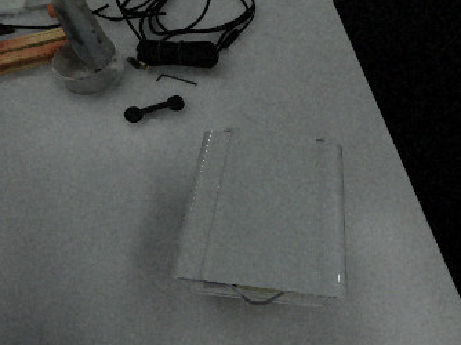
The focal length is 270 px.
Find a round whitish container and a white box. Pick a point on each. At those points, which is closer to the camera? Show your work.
Round whitish container: at (104, 64), depth ≈ 41.5 cm
White box: at (294, 229), depth ≈ 18.1 cm
Compare the depths: 18.1 < 41.5
Answer: white box
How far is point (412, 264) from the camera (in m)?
0.309
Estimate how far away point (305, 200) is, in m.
0.191
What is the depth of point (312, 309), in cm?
28.5
